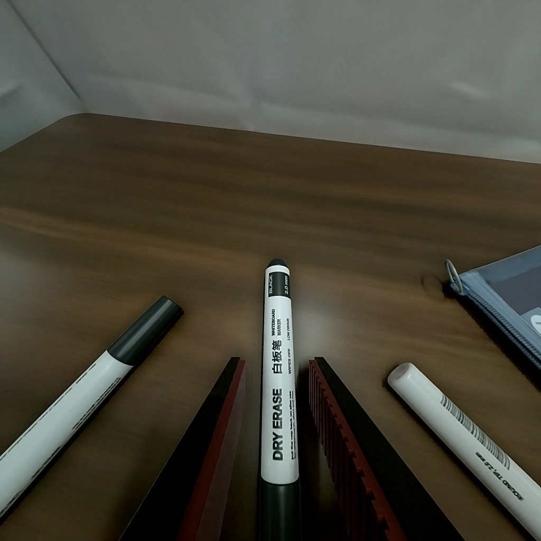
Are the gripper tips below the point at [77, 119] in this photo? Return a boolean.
true

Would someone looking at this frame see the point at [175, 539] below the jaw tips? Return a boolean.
true

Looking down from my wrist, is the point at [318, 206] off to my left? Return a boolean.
false

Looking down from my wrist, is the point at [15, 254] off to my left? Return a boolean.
true

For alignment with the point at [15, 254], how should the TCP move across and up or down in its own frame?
left by 20.4 cm, up by 6.8 cm

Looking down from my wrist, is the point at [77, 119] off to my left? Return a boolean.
true

